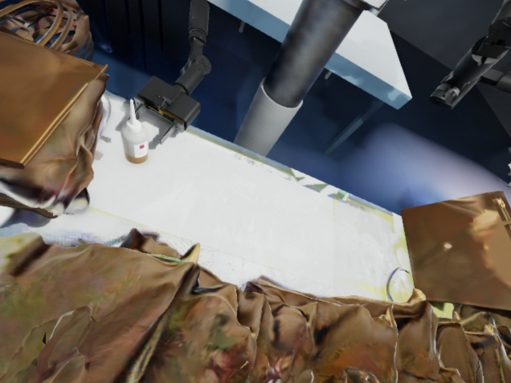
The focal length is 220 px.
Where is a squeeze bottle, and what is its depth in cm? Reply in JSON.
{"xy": [133, 144], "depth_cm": 50.2}
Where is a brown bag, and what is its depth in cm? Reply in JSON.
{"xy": [490, 251], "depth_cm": 65.6}
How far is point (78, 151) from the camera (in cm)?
42.1
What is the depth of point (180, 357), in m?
0.317
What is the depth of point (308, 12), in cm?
59.0
